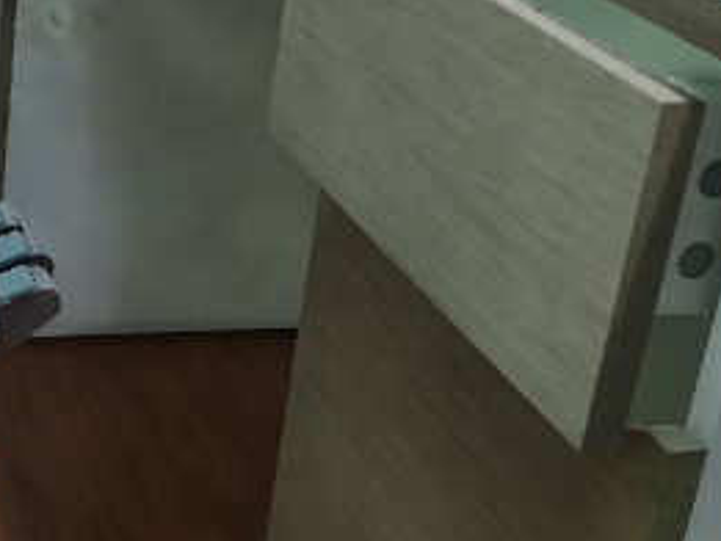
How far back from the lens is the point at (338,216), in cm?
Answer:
Approximately 87.2 cm.
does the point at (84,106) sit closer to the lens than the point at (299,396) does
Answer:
no
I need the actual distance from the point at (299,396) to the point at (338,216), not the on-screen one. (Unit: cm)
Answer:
~11.7 cm
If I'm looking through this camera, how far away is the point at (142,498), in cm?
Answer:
Approximately 155.7 cm.
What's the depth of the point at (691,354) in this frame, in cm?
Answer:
It's about 100.8 cm away.
